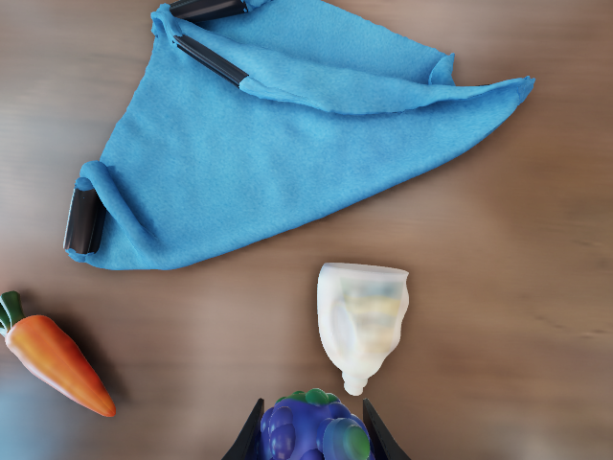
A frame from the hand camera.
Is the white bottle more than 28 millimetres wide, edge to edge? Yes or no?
yes
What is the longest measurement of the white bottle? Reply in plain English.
around 97 millimetres
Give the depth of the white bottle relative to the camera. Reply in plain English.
Roughly 155 millimetres from the viewpoint.
